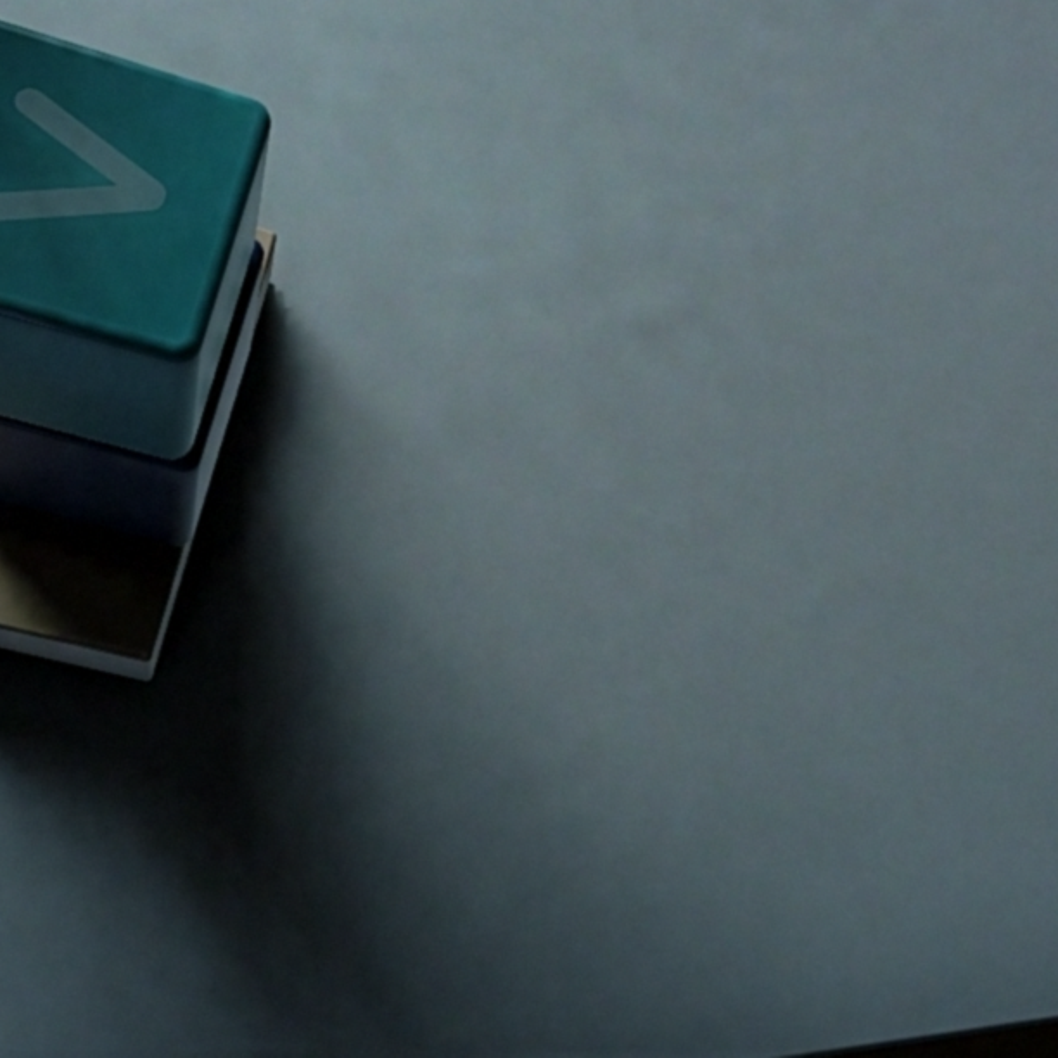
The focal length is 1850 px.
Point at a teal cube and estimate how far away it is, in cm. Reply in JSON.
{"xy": [33, 151], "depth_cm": 17.2}
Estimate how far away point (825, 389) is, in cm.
27.6
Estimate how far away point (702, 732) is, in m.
0.253
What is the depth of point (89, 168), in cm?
17.3
